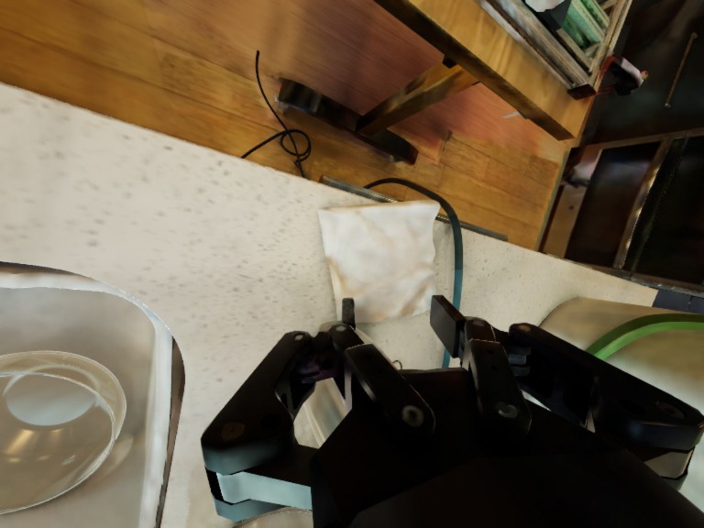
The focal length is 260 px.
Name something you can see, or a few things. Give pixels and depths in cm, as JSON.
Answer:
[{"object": "dark cord", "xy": [456, 235], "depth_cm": 27.5}, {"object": "white paper towel", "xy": [396, 258], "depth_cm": 26.2}]

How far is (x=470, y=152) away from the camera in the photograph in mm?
1404

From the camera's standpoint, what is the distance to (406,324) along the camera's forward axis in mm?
297

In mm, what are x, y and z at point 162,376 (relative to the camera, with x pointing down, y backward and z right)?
(104, -240, -175)

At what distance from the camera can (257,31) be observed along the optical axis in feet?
3.027

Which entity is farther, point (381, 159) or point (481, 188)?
point (481, 188)

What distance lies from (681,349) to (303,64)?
124.7 centimetres

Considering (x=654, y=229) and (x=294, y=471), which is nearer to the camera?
(x=294, y=471)

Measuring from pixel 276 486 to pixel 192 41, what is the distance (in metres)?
1.233

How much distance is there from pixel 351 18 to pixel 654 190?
5.399 feet

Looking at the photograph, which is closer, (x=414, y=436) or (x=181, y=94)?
(x=414, y=436)

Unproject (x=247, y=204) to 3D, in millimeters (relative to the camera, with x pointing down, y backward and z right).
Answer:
(-47, -205, -83)

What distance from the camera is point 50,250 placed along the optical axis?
16.7 cm

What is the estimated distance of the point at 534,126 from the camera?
1543 millimetres

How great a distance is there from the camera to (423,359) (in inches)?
12.63

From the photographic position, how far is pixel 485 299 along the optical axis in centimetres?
34.0

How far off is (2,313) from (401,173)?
1.266 m

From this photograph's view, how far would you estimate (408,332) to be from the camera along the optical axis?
30.1 cm
